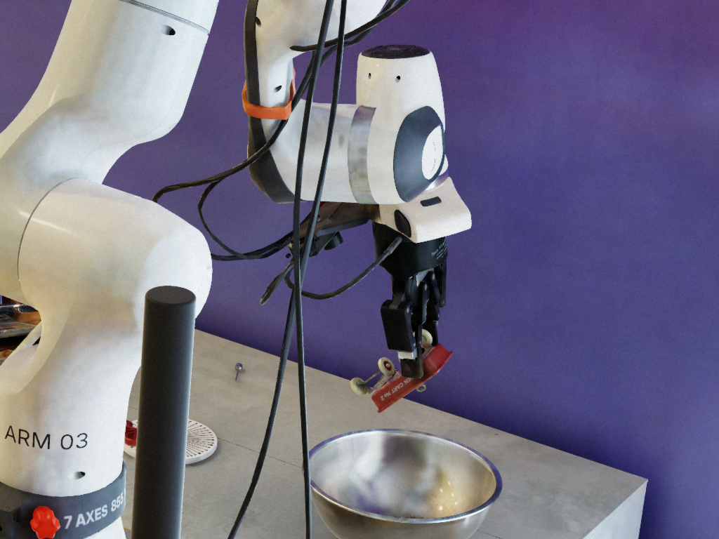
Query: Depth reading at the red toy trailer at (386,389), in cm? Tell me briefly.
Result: Close to 232 centimetres.
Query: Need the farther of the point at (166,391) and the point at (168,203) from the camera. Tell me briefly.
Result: The more distant is the point at (168,203).
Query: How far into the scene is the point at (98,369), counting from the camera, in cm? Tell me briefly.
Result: About 169 centimetres.
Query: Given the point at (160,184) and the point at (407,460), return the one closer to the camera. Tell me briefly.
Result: It looks like the point at (407,460) is nearer.
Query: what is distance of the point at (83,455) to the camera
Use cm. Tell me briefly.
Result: Close to 173 centimetres.
